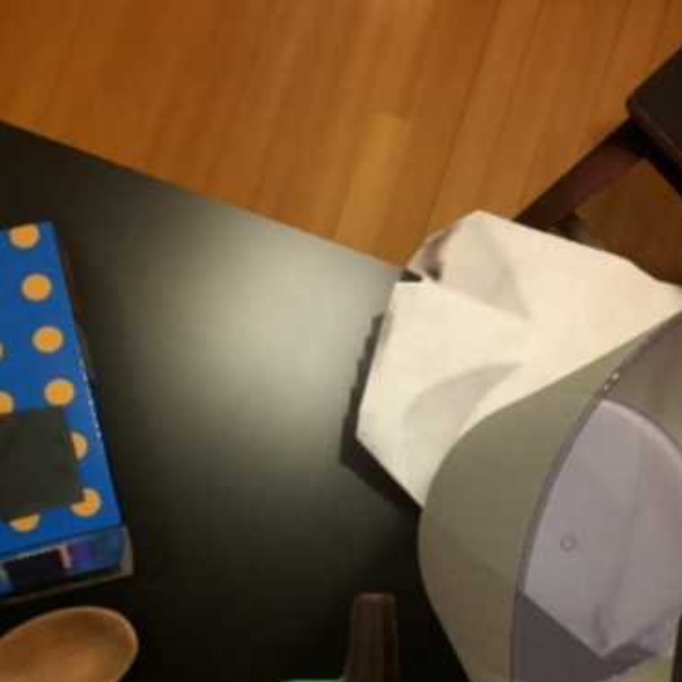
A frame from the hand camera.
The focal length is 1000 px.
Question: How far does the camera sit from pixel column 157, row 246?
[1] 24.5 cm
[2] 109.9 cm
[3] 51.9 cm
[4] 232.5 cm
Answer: [3]

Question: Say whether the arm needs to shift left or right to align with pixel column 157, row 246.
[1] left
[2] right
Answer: [1]

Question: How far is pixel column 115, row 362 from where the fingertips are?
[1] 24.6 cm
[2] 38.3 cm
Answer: [2]

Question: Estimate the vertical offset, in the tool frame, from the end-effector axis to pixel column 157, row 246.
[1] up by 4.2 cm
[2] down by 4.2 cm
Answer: [1]

